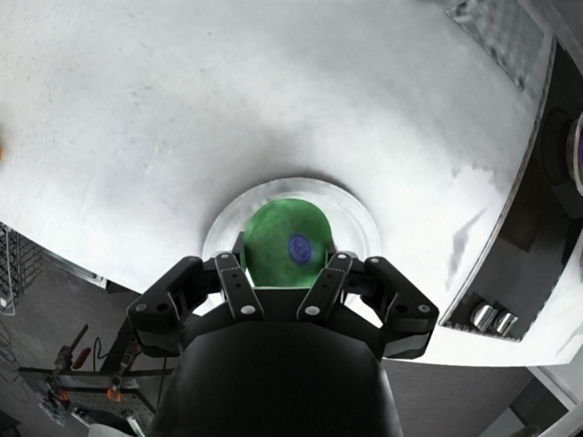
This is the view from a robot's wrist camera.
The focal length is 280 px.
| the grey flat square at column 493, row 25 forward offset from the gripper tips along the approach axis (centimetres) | 10.2 |
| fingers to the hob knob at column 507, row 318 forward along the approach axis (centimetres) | 7.9 |
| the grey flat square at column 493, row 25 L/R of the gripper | right |
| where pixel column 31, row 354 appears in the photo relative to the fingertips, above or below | below |
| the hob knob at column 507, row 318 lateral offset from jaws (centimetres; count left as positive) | -36.0 |
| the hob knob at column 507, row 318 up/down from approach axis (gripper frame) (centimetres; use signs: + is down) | +18.6 |
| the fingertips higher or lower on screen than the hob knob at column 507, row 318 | higher |
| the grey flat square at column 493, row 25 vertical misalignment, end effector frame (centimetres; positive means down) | -23.5 |
